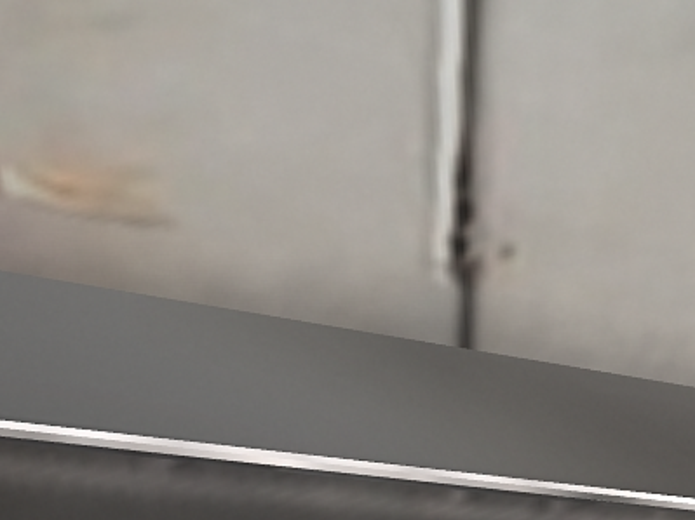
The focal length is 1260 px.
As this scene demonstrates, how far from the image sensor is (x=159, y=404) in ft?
0.381

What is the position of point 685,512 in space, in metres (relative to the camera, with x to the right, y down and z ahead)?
(0.036, 0.027, 0.133)

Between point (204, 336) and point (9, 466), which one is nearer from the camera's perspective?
point (9, 466)

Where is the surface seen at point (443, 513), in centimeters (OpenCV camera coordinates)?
(0.9, 2.4, 12.1)

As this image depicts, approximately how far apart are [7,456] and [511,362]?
7.6cm

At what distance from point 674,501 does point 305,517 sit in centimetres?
4.2

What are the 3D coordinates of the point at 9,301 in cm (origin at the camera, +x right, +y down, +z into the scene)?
(-3.4, 0.4, 12.9)

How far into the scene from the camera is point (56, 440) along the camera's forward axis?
10.4 cm

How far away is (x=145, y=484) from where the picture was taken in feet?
0.355

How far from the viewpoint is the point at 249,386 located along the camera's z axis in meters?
0.127

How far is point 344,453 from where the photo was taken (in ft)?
0.388

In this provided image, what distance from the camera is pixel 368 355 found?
0.147m

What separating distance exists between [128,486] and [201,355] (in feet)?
0.082

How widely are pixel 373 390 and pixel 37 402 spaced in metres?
0.040

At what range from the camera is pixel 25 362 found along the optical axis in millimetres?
116

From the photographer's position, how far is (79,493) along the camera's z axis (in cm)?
10.6

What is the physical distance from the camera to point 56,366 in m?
0.117
